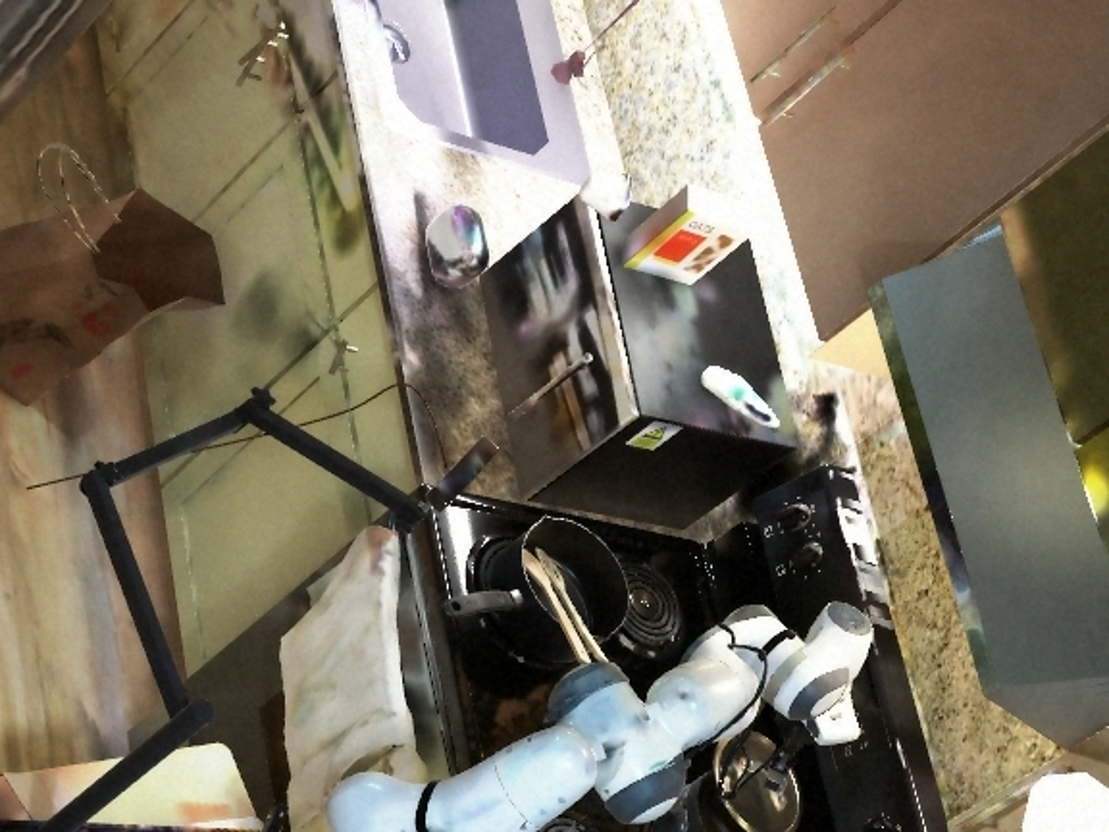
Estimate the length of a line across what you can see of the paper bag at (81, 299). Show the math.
Actual size ≈ 45.4 cm
Edge pixels: (14, 398), (153, 196)
Size in the image = √((153 - 14)² + (398 - 196)²) = 245 px
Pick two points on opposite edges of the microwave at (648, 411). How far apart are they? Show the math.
Actual size ≈ 52.2 cm
Edge pixels: (612, 221), (670, 527)
Size in the image = √((670 - 612)² + (527 - 221)²) = 311 px
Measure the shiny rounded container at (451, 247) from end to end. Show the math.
Actual size ≈ 13.2 cm
Edge pixels: (449, 206), (465, 284)
Size in the image = √((465 - 449)² + (284 - 206)²) = 80 px
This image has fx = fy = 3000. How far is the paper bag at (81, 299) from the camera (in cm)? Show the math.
Depth = focal length · actual size / size in the image = 3000 · 45.4 / 245 = 555.9 cm
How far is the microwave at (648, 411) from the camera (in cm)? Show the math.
Depth = focal length · actual size / size in the image = 3000 · 52.2 / 311 = 503.5 cm
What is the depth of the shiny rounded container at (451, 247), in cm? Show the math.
Depth = focal length · actual size / size in the image = 3000 · 13.2 / 80 = 495.0 cm
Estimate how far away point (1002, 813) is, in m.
3.99
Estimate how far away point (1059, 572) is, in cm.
392.6
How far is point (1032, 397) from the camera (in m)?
4.05
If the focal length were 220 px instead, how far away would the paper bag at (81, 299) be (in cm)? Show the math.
Depth = focal length · actual size / size in the image = 220 · 45.4 / 245 = 40.8 cm
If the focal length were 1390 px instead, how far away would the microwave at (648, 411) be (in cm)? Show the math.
Depth = focal length · actual size / size in the image = 1390 · 52.2 / 311 = 233.3 cm
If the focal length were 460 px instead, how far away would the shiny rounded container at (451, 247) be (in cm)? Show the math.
Depth = focal length · actual size / size in the image = 460 · 13.2 / 80 = 75.9 cm
